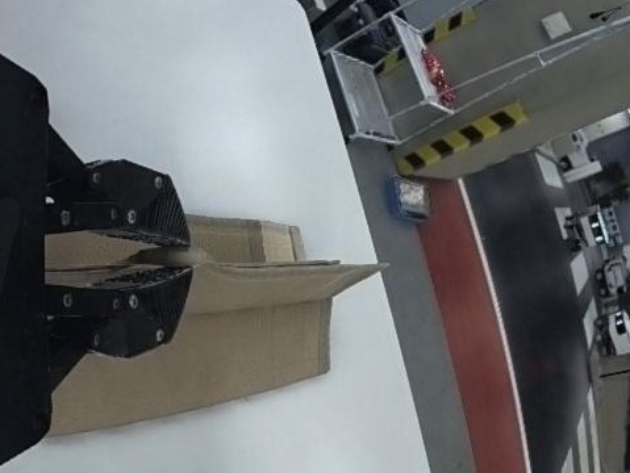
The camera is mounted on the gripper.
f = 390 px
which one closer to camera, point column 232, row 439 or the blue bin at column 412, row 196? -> Point column 232, row 439
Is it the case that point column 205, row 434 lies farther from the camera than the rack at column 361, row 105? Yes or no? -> No
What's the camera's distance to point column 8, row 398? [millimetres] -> 57 mm
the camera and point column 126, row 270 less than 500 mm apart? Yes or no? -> Yes
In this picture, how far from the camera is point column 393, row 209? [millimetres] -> 2008 mm
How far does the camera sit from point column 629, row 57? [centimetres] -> 125.0 cm
